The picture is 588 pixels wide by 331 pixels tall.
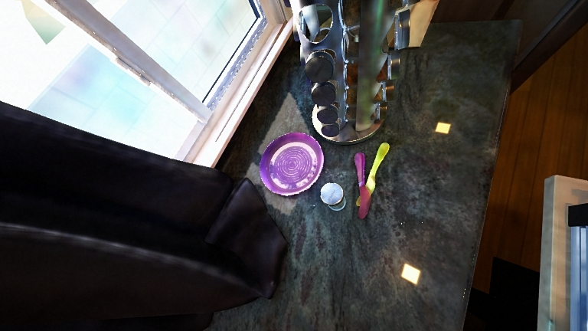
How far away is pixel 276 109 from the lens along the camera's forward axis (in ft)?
1.99

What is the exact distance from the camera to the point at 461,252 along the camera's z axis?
0.32 metres

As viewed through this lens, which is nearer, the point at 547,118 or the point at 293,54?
the point at 293,54

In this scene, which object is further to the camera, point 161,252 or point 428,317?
point 428,317

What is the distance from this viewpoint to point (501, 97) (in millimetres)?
395

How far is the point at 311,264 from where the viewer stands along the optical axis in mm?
394

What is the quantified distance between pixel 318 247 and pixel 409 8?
623 millimetres

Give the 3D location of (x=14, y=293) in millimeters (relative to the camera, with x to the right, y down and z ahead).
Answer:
(-272, 125, 171)

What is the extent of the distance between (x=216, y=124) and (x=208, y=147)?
3.22 inches

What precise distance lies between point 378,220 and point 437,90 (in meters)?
0.36

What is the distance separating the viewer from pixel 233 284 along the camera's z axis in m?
0.33

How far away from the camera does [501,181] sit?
1.05 metres

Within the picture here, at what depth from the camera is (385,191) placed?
0.40m

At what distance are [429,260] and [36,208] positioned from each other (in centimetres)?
58.2

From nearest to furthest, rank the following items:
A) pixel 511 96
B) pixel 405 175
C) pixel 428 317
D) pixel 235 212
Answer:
pixel 428 317 → pixel 405 175 → pixel 235 212 → pixel 511 96

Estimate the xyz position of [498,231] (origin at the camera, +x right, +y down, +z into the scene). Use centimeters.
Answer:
(113.5, 36.3, 97.4)

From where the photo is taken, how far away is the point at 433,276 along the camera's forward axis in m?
0.32

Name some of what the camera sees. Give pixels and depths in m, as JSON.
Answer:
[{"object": "spice jar", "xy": [387, 96], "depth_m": 0.342}, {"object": "window sash", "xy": [110, 35], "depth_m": 0.311}, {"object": "purple plastic plate", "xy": [297, 172], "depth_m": 0.487}]
